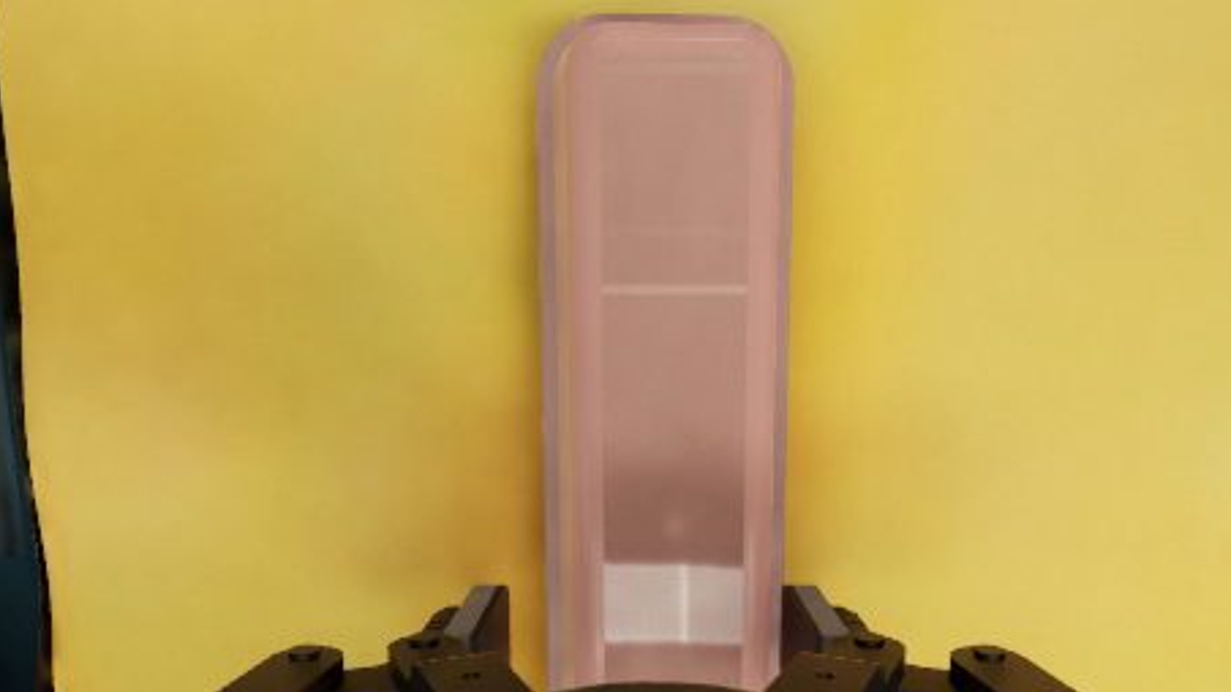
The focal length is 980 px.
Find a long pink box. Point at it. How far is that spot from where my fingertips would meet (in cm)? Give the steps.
Where the fingertips would meet: pixel (645, 633), depth ≈ 20.8 cm
Long pink box: pixel (635, 532), depth ≈ 19.6 cm
Ahead = object depth - fingertip depth = 19.6 - 20.8 = -1.2 cm
Right of the fingertips ≈ -0.2 cm
Down from the fingertips ≈ -2.2 cm
Total distance = sqrt(ahead^2 + right^2 + down^2) = sqrt((-1.2)^2 + (-0.2)^2 + (-2.2)^2) = 2.5 cm
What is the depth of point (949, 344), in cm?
21.9
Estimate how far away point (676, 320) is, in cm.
18.9
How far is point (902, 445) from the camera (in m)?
0.223
